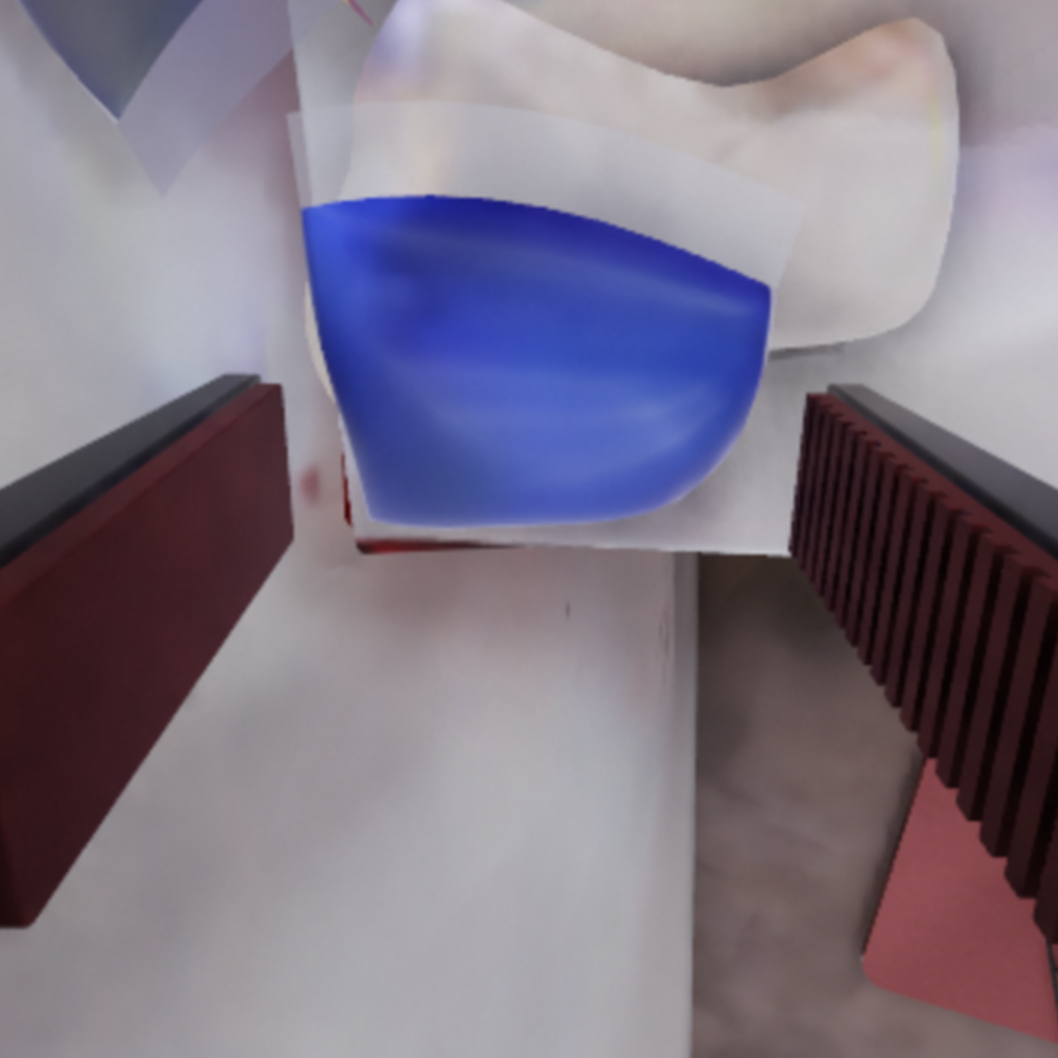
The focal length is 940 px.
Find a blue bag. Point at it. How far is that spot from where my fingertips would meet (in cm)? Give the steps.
Where the fingertips would meet: at (542, 457), depth: about 12.6 cm
Blue bag: at (427, 235), depth: about 10.3 cm
Ahead = object depth - fingertip depth = 10.3 - 12.6 = -2.3 cm
Right of the fingertips: about -1.3 cm
Down from the fingertips: about -2.3 cm
Distance = sqrt(ahead^2 + right^2 + down^2) = sqrt((-2.3)^2 + (-1.3)^2 + (-2.3)^2) = 3.5 cm
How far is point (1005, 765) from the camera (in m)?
0.067
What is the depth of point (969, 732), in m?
0.072
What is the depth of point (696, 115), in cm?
11.4
